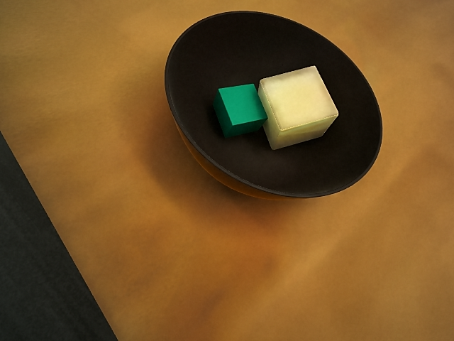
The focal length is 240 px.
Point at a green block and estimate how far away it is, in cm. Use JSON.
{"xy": [235, 109], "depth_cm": 21.0}
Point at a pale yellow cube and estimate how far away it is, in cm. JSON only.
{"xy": [296, 114], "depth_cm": 19.9}
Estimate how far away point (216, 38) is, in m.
0.213
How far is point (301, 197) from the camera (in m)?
0.149
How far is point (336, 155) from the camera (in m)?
0.215
